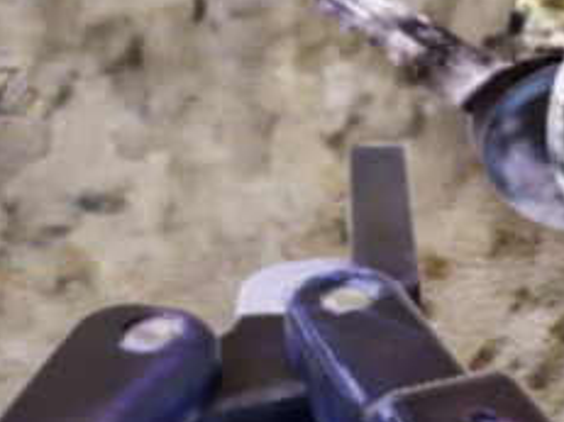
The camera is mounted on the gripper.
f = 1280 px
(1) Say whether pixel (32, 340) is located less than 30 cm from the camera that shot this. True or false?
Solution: True.
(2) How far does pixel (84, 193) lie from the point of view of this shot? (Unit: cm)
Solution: 18.6 cm.
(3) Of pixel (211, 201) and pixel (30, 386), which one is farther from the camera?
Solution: Pixel (211, 201).
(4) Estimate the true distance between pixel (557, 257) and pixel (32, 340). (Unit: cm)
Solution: 8.2 cm.
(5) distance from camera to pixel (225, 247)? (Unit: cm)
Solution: 19.2 cm.
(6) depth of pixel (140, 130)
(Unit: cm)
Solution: 18.3 cm.
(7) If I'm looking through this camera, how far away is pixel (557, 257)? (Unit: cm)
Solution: 19.7 cm.
